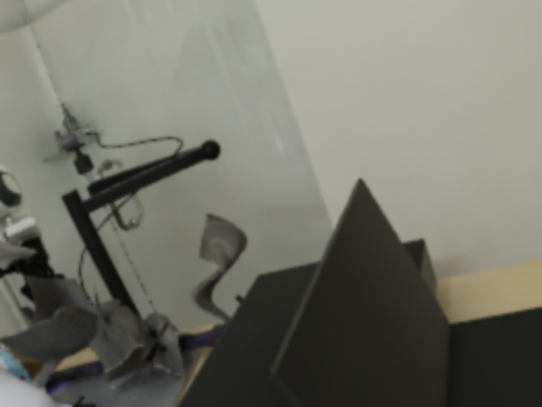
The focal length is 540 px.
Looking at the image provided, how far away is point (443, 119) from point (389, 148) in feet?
0.426

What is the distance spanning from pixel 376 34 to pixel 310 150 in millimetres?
291

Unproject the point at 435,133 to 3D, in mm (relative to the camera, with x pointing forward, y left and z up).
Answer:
(1053, -330, 146)

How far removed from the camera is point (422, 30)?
3.225 feet

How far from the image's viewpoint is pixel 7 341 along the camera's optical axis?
811mm

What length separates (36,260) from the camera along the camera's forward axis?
102.8cm

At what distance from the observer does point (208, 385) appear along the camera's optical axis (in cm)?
66.3

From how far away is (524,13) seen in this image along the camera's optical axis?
899mm

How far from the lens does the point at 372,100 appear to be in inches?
42.26

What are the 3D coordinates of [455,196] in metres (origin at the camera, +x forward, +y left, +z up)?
(1.087, -0.387, 0.020)

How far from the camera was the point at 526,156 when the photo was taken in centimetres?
100.0

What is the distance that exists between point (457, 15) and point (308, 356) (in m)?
0.810

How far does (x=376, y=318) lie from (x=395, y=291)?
3.19 inches

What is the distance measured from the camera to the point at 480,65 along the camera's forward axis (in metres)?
0.968
